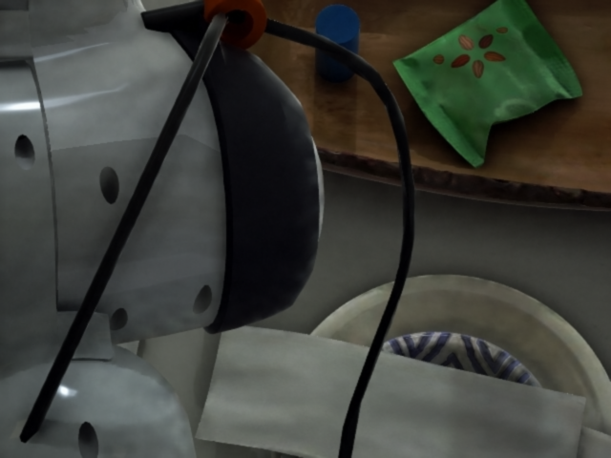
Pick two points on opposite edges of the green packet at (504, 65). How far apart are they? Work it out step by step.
Actual span ≈ 10.4 cm
Endpoints: (428, 119), (549, 34)
Span in pixels = √((549 − 428)² + (119 − 34)²) = 148 px
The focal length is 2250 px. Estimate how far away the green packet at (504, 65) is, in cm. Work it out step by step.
Depth = focal length × actual span / span in pixels = 2250 × 10.4 / 148 = 158.1 cm
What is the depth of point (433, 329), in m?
1.477
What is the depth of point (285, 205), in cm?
82.3
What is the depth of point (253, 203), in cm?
81.7
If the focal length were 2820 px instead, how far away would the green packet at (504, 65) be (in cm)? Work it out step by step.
Depth = focal length × actual span / span in pixels = 2820 × 10.4 / 148 = 198.2 cm
